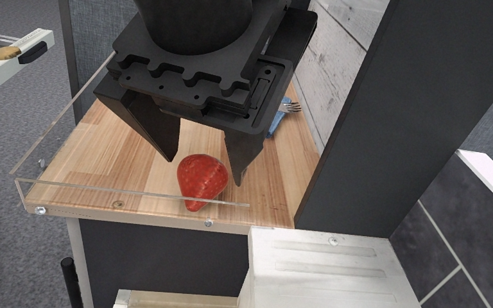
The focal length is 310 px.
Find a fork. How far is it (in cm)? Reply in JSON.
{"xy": [285, 110], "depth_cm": 39.9}
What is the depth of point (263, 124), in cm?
15.1
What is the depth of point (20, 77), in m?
1.442
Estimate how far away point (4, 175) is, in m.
0.983
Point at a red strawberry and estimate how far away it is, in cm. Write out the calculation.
Pixel: (199, 175)
Edges: (176, 173), (228, 179)
Apparent size = √((228 − 176)² + (179 − 173)²) = 52 px
Actual size ≈ 4.0 cm
Depth = focal length × actual size / apparent size = 310 × 4.0 / 52 = 23.8 cm
